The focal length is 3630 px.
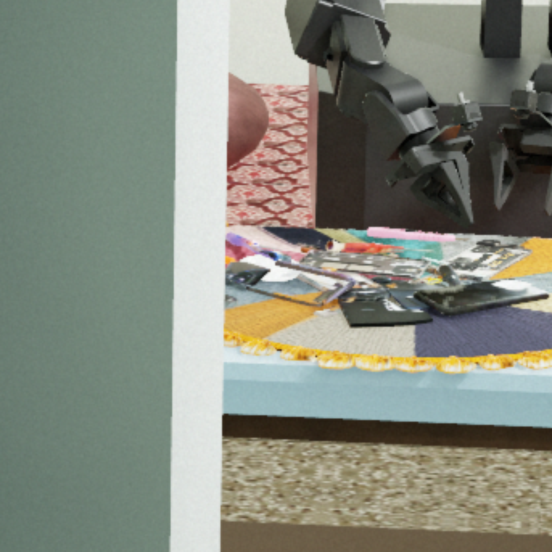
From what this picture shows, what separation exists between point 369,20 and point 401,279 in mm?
380

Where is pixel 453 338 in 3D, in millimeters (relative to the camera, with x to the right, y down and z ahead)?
(198, 70, 4066)

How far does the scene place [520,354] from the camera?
4016 mm

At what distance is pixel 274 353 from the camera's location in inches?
157.89

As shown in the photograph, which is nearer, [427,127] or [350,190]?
[427,127]

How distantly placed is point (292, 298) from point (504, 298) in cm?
24.5

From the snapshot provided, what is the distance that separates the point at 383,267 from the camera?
431.1cm

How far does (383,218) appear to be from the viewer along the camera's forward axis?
15.540 feet

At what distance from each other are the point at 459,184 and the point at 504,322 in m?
0.238

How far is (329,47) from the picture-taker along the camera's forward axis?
450.8 cm

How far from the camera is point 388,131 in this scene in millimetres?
4323

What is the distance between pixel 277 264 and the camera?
426.5cm

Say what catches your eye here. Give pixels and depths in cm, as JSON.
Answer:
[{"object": "black glossy phone", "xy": [515, 295], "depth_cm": 420.5}, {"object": "flat black panel", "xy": [385, 309], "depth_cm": 415.0}]

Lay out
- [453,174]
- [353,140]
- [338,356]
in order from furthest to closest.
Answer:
[353,140]
[453,174]
[338,356]

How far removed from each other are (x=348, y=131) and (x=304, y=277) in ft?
1.638

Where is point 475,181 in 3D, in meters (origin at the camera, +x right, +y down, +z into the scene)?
(0.260, -0.124, 4.724)

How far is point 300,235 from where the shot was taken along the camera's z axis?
4.459 m

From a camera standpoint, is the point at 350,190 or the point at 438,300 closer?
the point at 438,300
